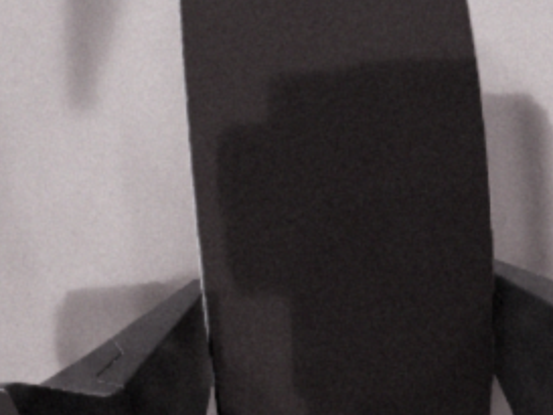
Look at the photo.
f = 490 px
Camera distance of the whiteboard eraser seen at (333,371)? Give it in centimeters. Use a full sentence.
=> The whiteboard eraser seen at (333,371) appears at a camera distance of 8.7 centimetres.
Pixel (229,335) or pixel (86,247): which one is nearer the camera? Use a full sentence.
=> In this photo, of pixel (229,335) and pixel (86,247), the one closer to the camera is pixel (229,335).
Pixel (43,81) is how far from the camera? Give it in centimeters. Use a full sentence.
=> The camera is separated from pixel (43,81) by 12.1 centimetres.
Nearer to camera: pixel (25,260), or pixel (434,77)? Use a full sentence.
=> Comparing how far pixel (25,260) and pixel (434,77) are from the camera, the nearer is pixel (434,77).
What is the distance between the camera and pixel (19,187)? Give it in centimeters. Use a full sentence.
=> Seen from the camera, pixel (19,187) lies at a depth of 12.1 centimetres.
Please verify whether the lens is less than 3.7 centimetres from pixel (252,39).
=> no
